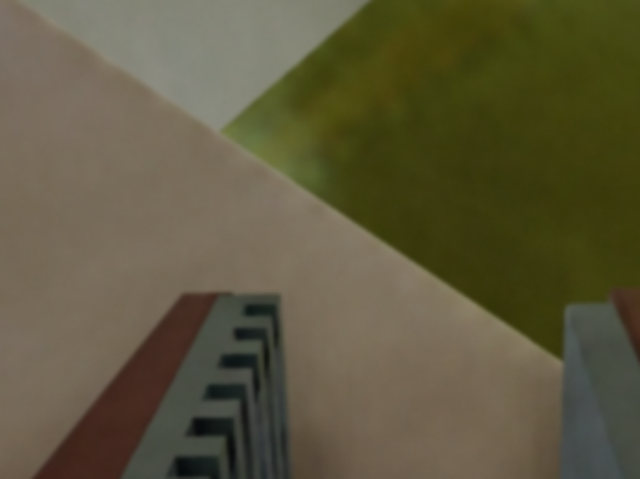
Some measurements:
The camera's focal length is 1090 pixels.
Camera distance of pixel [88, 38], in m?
From where the picture was taken, pixel [88, 38] is about 0.534 meters away.

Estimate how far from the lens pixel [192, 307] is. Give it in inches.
From the lens, pixel [192, 307] is about 2.8 inches away.

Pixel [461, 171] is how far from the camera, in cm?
Pixel [461, 171] sits 19.8 centimeters from the camera.

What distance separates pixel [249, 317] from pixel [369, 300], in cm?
The estimated distance from pixel [369, 300] to pixel [249, 317] is 3.2 centimeters.

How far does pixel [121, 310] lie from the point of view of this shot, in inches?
The distance between the lens and pixel [121, 310] is 3.9 inches.

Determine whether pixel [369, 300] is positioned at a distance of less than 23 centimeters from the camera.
Yes

